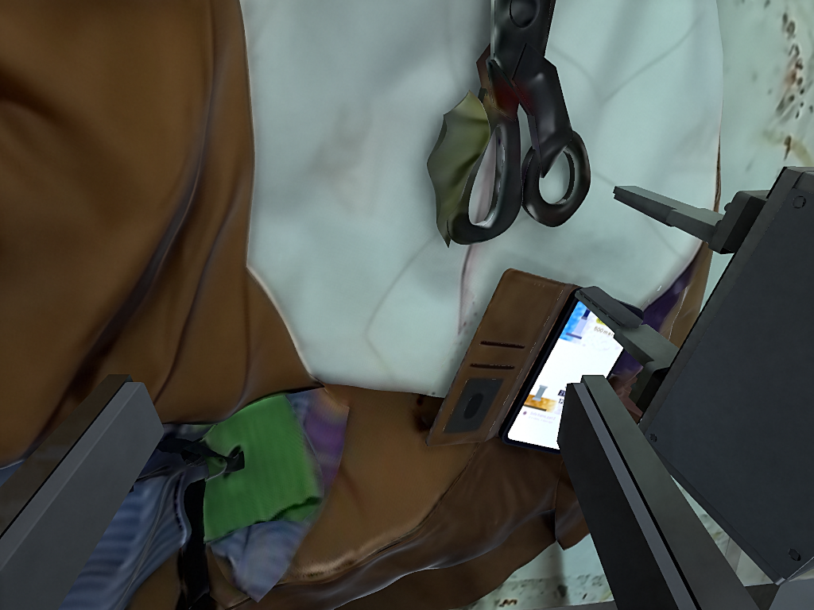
Measured sideways from the fingers, the position of the green cloth scrap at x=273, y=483 is 8.5cm left.
Along the gripper's pointing direction, the black scissors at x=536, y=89 lie ahead of the fingertips by 22.6cm.
Straight-line range from the fingertips to the black cord at x=195, y=515: 25.2cm.
The left/right gap between the gripper fingers and the black scissors measures 8.7cm right.
The gap from the gripper tips to pixel x=234, y=492 is around 26.0cm.
Along the tool axis, the green cloth scrap sits beyond the tool tip by 13.0cm.
